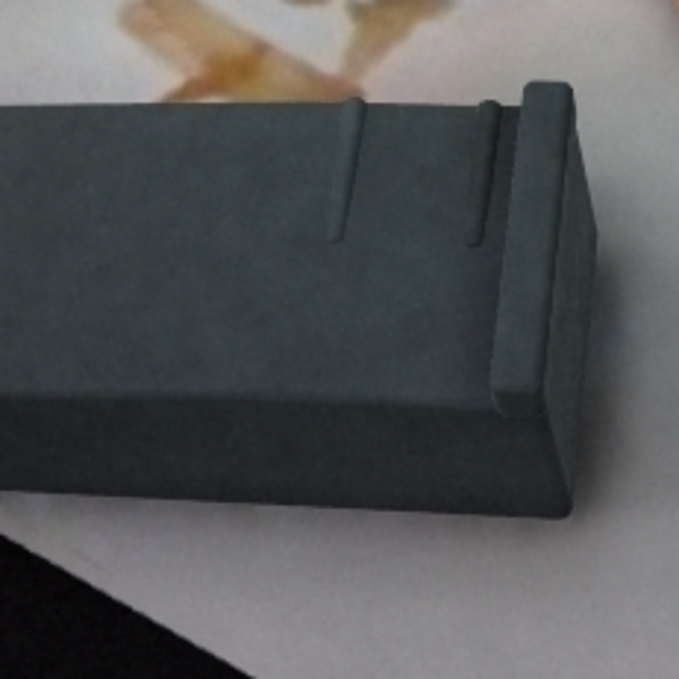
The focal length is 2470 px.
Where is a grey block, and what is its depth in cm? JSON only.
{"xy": [368, 339], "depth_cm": 39.1}
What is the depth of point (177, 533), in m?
0.423
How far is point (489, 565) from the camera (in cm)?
41.3
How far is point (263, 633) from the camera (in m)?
0.412
